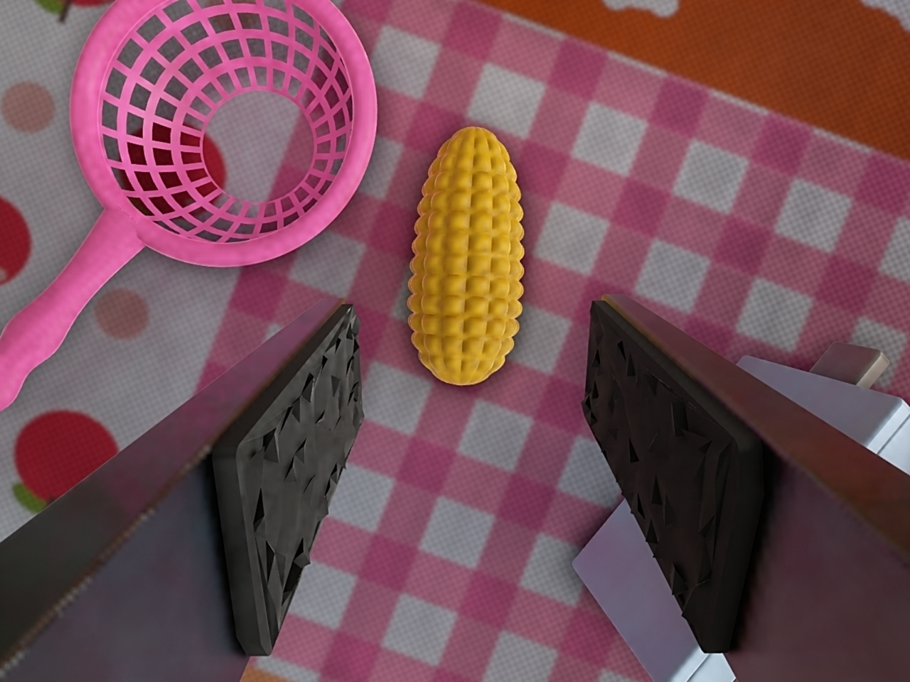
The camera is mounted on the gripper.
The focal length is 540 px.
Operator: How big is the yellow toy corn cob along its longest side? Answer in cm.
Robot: about 6.1 cm
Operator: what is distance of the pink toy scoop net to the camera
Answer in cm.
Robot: about 12.2 cm
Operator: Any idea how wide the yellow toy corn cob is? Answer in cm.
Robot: about 2.6 cm
